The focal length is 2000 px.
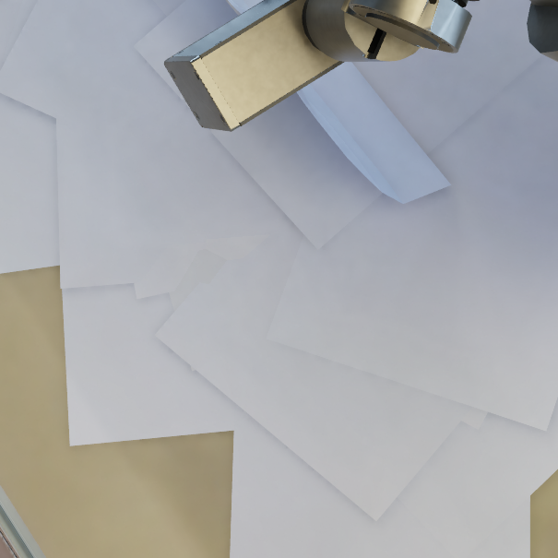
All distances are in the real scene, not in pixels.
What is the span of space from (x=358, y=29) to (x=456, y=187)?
451 millimetres

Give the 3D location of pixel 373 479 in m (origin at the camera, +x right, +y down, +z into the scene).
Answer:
(0.066, 0.140, 1.396)

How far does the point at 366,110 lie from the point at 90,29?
0.222 metres

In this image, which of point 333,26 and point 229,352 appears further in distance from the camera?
point 229,352

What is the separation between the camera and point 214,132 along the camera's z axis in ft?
4.821

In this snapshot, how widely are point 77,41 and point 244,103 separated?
17.65 inches

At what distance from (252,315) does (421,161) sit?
16.3cm

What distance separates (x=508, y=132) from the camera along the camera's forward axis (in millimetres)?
1437

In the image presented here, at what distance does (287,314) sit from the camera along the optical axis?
1431mm

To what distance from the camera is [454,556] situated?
1378 millimetres

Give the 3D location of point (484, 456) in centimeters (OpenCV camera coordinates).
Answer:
(14.4, 12.4, 139.1)

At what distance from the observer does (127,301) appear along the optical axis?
145.5 cm

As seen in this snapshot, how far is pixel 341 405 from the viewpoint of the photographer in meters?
1.411

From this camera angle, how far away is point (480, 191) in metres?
1.430

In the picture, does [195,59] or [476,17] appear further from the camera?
[476,17]

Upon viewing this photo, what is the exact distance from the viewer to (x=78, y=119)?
1490 mm

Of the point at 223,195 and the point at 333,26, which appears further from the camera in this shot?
the point at 223,195
